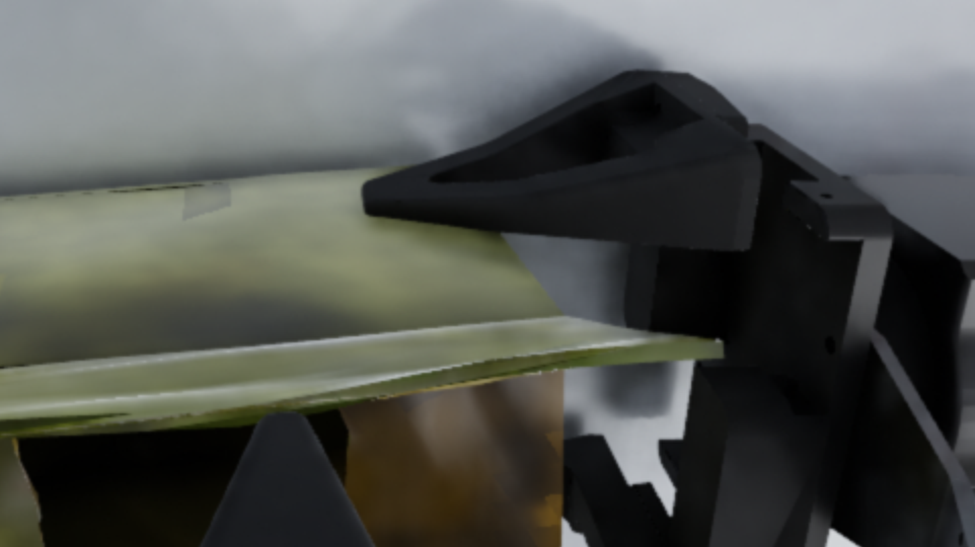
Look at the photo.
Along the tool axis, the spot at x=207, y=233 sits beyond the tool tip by 9.4 cm.
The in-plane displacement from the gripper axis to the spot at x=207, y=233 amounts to 1.5 cm left and 3.0 cm down.
